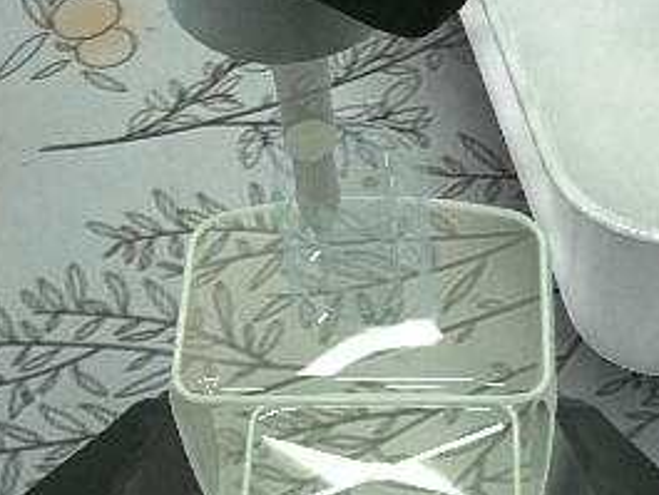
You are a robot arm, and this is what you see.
Euclidean distance the small clear bottle located at (339, 419) to pixel (508, 68) = 6.7 cm
Euclidean distance pixel (650, 491) to pixel (26, 222) = 12.7 cm
Euclidean distance pixel (593, 317) to pixel (259, 65) = 6.9 cm
Euclidean distance pixel (60, 90) to pixel (123, 192) = 2.2 cm
